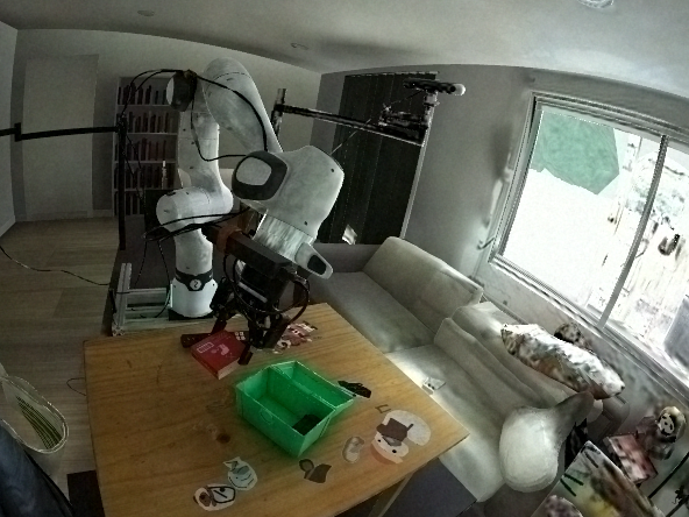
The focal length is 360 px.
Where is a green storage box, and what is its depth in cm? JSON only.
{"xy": [288, 404], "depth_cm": 57.9}
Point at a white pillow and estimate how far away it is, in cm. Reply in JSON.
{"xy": [521, 455], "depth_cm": 99.7}
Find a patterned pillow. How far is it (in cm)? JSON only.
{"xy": [541, 345], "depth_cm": 131.3}
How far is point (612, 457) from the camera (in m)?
0.95
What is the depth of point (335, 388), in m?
0.61
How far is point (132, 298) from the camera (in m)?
1.15
